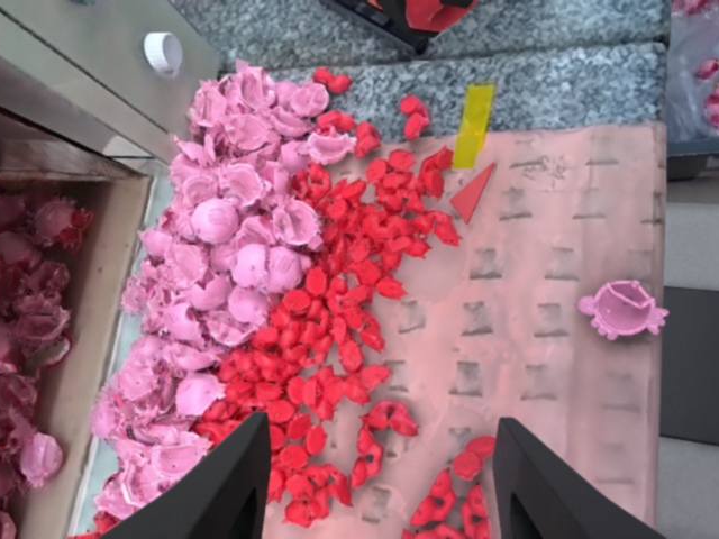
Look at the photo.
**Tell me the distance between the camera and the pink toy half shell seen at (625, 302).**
Around 293 mm

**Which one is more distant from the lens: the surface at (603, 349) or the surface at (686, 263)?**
The surface at (686, 263)

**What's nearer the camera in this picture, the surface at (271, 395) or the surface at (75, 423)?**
The surface at (271, 395)

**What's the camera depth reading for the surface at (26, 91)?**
Around 369 mm

